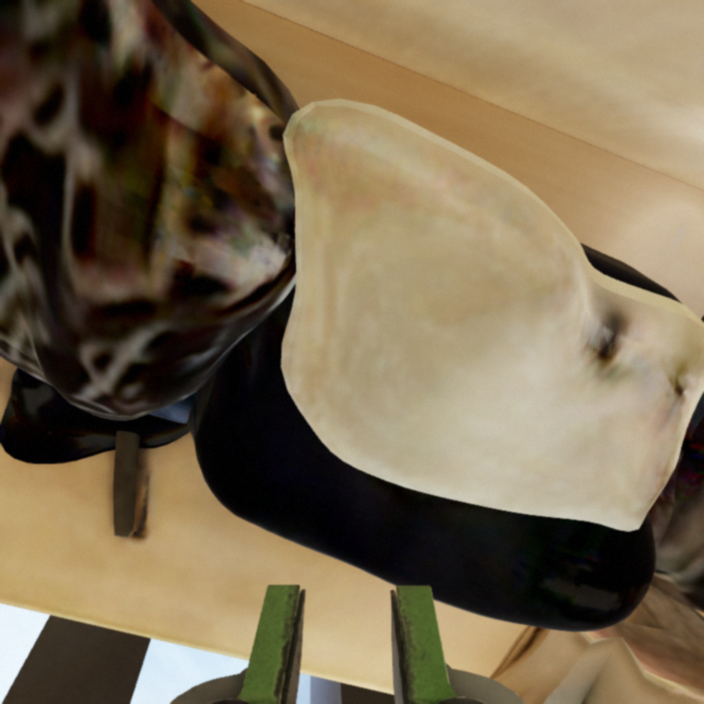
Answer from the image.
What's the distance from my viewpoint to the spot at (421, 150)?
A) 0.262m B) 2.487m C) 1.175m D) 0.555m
A
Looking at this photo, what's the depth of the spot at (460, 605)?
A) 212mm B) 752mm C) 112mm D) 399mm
D
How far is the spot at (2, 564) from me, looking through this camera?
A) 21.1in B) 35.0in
A
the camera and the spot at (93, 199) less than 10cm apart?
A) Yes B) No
B
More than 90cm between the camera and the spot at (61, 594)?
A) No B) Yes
A
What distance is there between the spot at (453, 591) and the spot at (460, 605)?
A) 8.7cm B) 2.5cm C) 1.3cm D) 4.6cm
C
